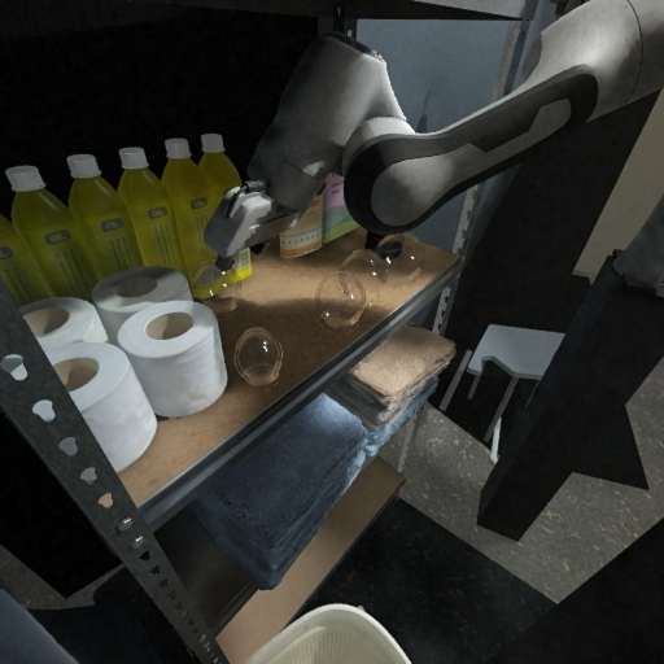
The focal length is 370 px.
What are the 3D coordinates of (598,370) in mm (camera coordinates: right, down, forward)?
(593, 85, 832)

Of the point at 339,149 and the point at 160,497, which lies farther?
the point at 339,149

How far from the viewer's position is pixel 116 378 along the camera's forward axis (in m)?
0.349

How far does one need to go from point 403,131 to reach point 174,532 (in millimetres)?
778

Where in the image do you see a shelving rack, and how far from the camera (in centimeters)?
(173, 576), 44.4 centimeters

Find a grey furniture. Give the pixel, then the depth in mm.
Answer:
(520, 355), 1412 mm

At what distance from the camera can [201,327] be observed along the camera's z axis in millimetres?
418

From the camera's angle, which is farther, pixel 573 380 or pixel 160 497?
pixel 573 380

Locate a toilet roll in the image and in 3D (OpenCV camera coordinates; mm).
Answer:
[183,380], at (-161, 53, 406)

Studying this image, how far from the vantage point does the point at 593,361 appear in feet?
2.708

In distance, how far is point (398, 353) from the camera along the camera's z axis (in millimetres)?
804

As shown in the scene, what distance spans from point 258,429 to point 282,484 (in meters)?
0.166

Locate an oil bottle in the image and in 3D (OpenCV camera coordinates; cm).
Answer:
(104, 234), at (-28.6, -12.3, 46.9)

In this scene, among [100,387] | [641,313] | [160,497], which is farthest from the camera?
[641,313]

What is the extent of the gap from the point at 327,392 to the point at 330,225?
361mm

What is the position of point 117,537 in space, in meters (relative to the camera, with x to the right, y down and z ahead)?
(-0.196, 0.188, 0.342)

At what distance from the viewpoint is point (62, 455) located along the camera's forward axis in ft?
0.866

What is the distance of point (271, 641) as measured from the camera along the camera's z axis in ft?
1.881

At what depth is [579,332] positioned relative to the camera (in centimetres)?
85.8

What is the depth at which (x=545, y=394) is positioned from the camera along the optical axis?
0.975m

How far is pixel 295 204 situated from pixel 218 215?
94 millimetres

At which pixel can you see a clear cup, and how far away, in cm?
(331, 293), 52.7 cm
